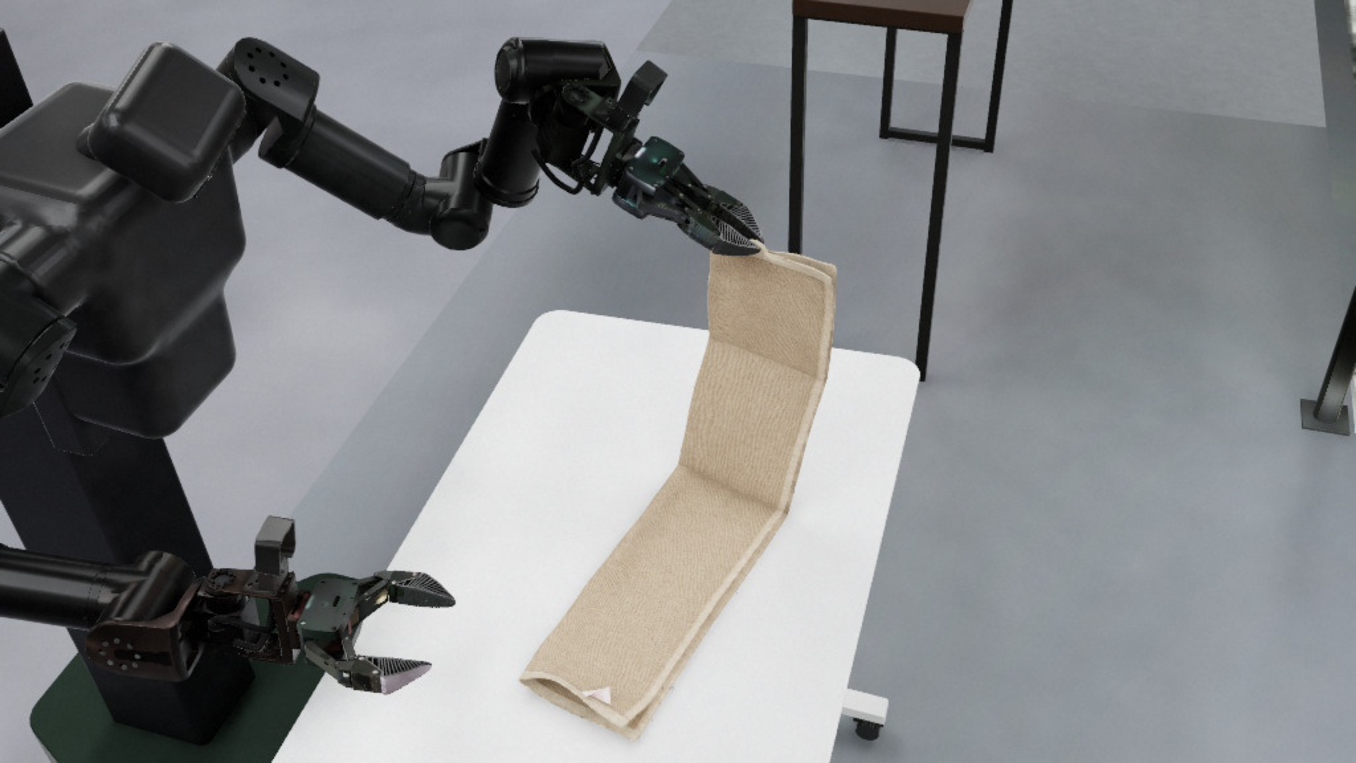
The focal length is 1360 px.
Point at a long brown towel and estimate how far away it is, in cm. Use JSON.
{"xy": [770, 424], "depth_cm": 172.8}
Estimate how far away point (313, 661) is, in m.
1.42
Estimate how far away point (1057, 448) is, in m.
3.00
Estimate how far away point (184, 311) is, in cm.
152.4
